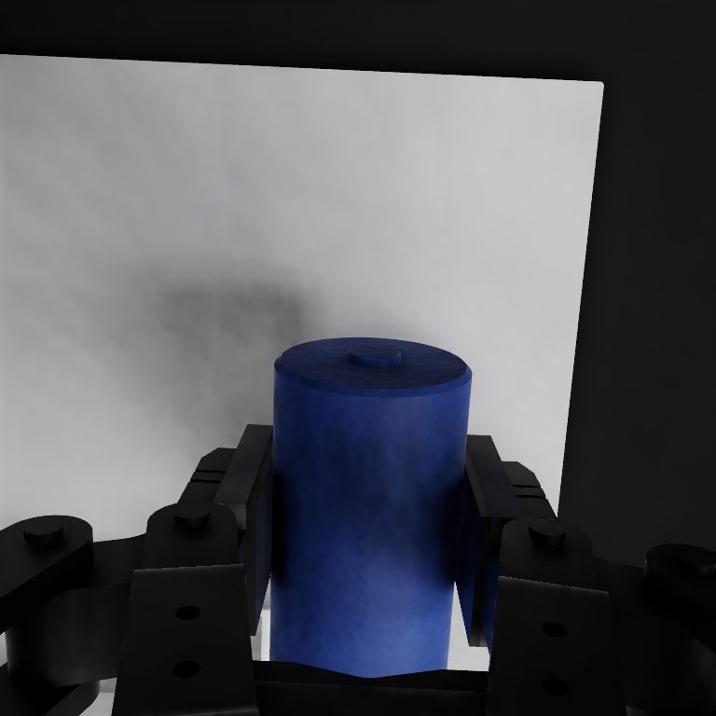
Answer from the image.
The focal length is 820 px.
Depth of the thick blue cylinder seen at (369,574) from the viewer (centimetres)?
12.8 cm, roughly.
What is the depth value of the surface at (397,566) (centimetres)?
Around 12.8 cm.
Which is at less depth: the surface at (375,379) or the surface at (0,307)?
The closer one is the surface at (375,379).
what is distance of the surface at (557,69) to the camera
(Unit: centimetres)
16.8 cm from the camera.
